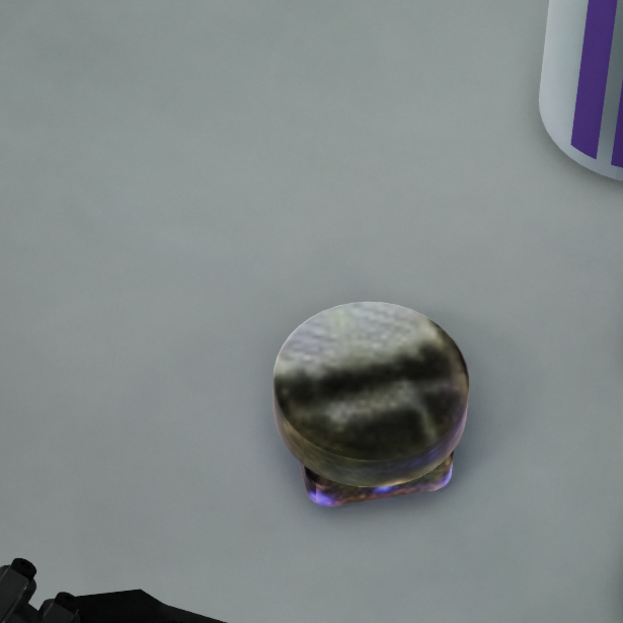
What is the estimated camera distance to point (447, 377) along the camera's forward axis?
3.246 ft

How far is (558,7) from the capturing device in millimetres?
1047

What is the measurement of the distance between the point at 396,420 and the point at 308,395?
0.029 metres

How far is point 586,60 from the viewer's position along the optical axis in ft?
3.429

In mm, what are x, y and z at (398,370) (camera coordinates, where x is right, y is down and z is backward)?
(27, 19, -991)

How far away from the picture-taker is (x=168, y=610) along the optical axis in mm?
763

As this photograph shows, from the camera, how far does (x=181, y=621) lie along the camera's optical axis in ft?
2.503

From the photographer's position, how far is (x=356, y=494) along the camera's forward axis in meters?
0.997

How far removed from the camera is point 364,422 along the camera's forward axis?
3.210ft

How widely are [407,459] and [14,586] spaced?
0.899ft

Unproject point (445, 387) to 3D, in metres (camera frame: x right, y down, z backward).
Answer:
(0.042, 0.024, -0.987)

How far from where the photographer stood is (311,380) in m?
0.988
